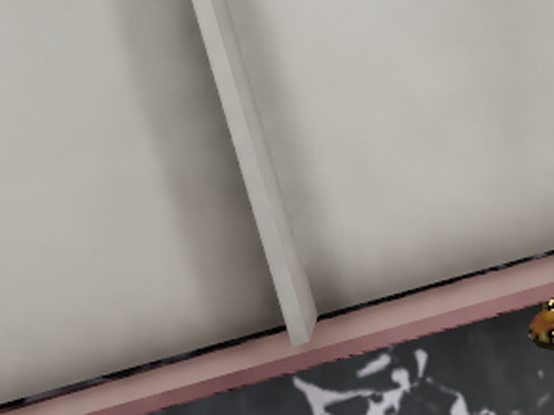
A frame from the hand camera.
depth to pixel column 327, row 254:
201 mm
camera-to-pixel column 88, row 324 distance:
204 mm
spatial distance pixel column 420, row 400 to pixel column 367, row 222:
32 mm
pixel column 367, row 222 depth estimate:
200 mm
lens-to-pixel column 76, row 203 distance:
204 mm
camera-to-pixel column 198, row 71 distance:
201 mm
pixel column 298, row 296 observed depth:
178 mm
